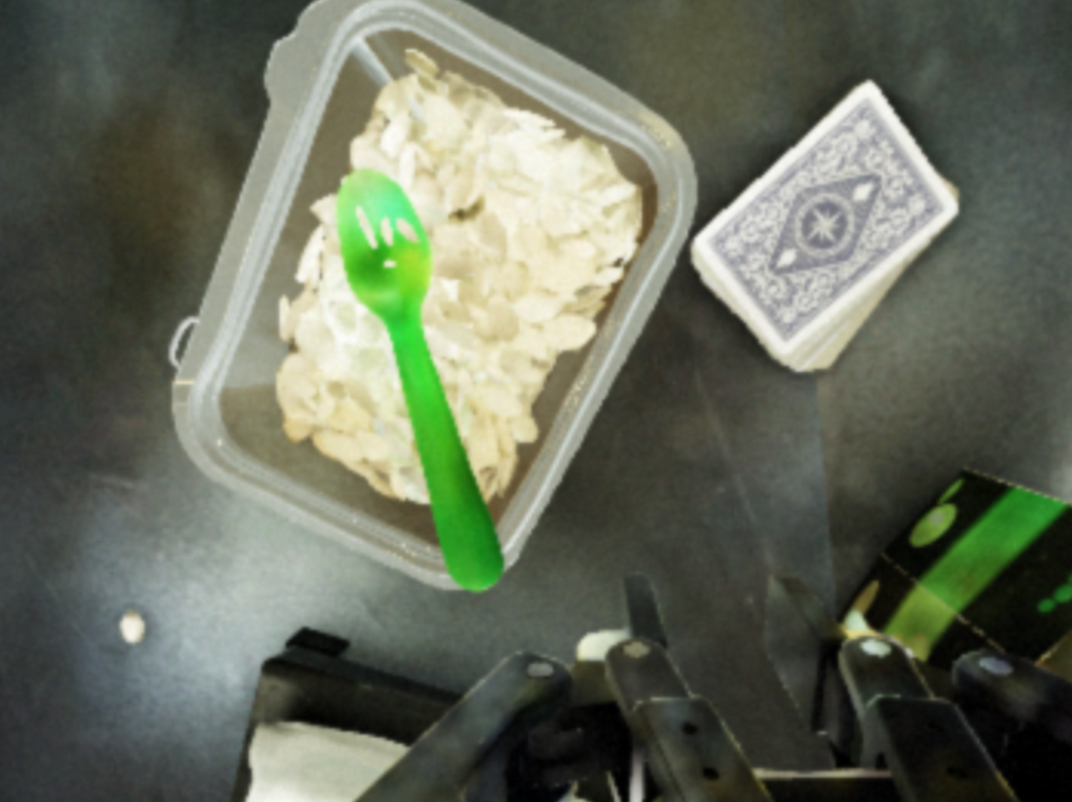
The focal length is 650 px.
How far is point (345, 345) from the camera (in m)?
0.259
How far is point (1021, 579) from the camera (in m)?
0.233
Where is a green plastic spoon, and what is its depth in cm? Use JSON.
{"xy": [385, 299], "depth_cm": 24.3}
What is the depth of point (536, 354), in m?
0.250
